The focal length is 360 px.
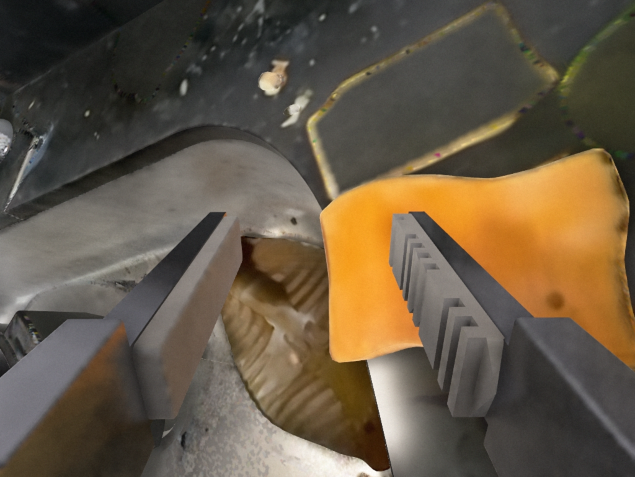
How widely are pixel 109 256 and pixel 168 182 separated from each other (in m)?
0.178

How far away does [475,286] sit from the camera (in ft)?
0.164

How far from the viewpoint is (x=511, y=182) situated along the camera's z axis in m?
0.136

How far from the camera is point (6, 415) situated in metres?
0.026

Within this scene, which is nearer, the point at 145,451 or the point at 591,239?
the point at 145,451

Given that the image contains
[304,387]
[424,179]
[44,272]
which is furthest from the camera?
[44,272]

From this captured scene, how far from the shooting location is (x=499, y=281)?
0.132 m

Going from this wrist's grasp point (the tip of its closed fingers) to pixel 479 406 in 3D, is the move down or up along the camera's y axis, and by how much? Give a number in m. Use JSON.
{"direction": "down", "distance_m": 0.019}

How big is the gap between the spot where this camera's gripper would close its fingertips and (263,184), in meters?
0.252

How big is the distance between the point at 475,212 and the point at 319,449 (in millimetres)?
262

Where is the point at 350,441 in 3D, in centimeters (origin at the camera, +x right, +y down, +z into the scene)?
(2.6, 16.4, 29.0)

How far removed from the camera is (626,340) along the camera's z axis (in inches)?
4.53

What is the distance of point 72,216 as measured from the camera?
0.318 metres

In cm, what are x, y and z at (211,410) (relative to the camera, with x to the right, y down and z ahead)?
(-10.4, 17.0, 35.4)

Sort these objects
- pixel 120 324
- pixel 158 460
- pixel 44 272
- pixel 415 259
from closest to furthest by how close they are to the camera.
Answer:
pixel 120 324
pixel 415 259
pixel 158 460
pixel 44 272

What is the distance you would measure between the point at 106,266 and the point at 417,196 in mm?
402

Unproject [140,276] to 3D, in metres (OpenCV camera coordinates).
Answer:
(-0.207, 0.045, 0.419)

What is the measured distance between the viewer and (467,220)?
0.466ft

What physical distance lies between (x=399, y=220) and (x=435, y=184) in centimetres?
8.3

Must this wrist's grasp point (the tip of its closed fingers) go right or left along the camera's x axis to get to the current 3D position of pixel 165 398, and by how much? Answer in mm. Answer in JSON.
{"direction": "left", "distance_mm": 17}

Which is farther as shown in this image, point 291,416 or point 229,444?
point 229,444

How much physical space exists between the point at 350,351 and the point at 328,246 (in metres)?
0.047

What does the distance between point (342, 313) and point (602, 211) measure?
10.3 cm

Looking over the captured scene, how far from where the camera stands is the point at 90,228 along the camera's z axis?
347 mm

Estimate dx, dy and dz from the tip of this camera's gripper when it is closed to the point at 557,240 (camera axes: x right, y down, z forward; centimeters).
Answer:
(8.4, 0.1, 4.5)

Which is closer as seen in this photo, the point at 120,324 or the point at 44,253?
the point at 120,324

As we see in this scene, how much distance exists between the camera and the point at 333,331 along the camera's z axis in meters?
0.161
